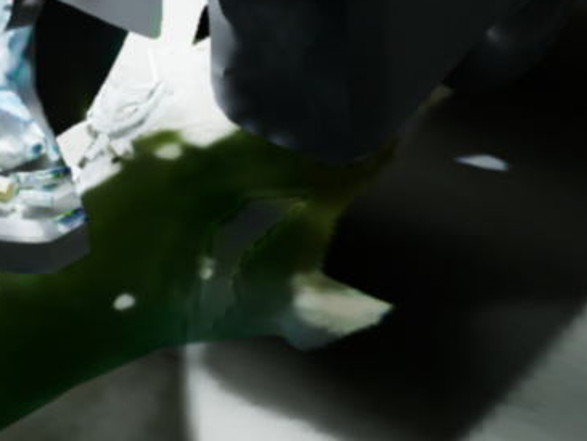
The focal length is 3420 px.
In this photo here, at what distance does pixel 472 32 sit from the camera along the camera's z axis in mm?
3994

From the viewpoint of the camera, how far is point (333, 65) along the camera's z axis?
148.84 inches

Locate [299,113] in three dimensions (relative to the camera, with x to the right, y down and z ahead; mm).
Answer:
(7, -120, 3849)

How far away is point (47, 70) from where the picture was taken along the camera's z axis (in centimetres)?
396.2

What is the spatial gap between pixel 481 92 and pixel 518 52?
0.238ft

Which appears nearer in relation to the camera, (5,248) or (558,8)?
(5,248)

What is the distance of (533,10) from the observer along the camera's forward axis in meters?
4.349

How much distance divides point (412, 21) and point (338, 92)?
0.121m

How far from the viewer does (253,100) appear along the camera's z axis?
3884mm

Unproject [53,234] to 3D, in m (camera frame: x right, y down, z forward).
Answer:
(-0.253, 0.014, 3.618)

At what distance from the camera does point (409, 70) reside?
388.3 centimetres

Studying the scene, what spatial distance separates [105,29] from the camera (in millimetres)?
3985

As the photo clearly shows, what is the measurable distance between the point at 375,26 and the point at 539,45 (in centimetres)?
62.8

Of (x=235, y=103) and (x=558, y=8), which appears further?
(x=558, y=8)

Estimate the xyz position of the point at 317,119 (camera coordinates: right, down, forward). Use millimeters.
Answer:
(27, -113, 3838)

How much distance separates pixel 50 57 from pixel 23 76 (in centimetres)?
17.2

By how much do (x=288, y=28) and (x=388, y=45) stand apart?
0.398 feet

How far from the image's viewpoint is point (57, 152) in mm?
3708

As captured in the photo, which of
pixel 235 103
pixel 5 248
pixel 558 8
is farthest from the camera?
pixel 558 8

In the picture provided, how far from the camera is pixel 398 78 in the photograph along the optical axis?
3.865 metres

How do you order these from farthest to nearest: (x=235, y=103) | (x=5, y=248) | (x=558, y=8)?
(x=558, y=8)
(x=235, y=103)
(x=5, y=248)

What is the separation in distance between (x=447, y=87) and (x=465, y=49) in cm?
26.7
